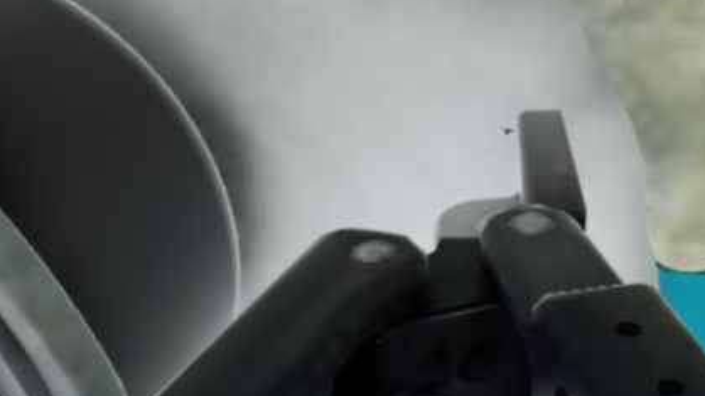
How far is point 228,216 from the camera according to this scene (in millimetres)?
196

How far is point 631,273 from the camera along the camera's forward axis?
0.649 feet

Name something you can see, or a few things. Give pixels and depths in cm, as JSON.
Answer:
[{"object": "skimmer", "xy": [648, 56], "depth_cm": 14.0}]

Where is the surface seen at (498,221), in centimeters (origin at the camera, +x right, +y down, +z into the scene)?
(1.7, 0.3, 12.3)

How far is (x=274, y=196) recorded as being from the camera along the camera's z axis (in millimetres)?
215

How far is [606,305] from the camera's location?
97 millimetres

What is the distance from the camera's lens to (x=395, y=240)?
0.398 feet

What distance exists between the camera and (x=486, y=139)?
0.641 ft

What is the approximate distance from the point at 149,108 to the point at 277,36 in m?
0.030

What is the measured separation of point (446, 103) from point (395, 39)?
0.049ft

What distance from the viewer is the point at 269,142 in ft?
0.690

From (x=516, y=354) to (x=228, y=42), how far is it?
0.104 meters

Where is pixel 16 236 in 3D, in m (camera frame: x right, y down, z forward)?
(-0.039, 0.004, 0.129)

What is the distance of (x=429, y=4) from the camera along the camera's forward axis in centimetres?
18.8
